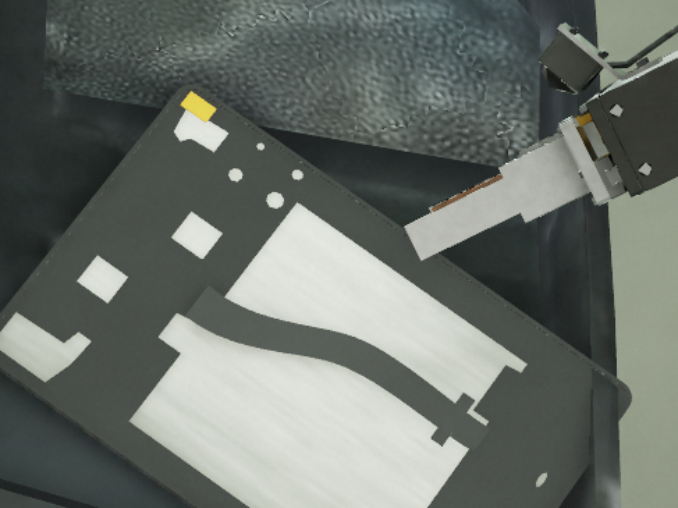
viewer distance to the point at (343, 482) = 1.4 m
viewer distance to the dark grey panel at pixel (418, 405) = 1.4 m
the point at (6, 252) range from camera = 1.4 m
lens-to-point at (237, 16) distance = 1.5 m
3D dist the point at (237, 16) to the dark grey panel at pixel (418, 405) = 0.2 m
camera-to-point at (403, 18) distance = 1.5 m
